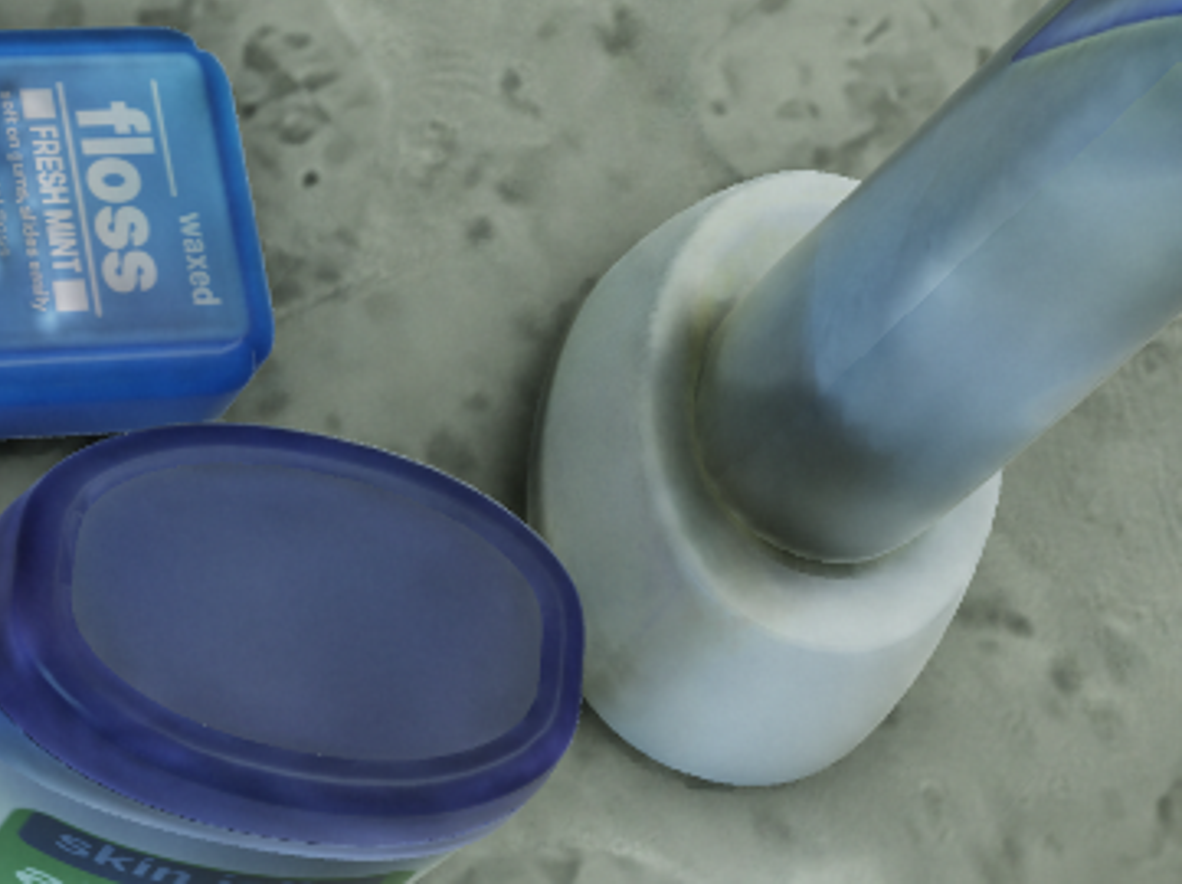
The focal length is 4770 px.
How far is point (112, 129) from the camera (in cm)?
48.2
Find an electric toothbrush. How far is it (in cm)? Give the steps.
Position in the image: (947, 374)
Edge pixels: (904, 141), (1121, 366)
Apparent size = √((1121 - 904)² + (366 - 141)²) = 313 px
Actual size ≈ 3.0 cm
Distance from the camera = focal length × actual size / apparent size = 4770 × 3.0 / 313 = 45.7 cm
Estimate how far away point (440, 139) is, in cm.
51.3
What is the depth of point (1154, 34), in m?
0.392
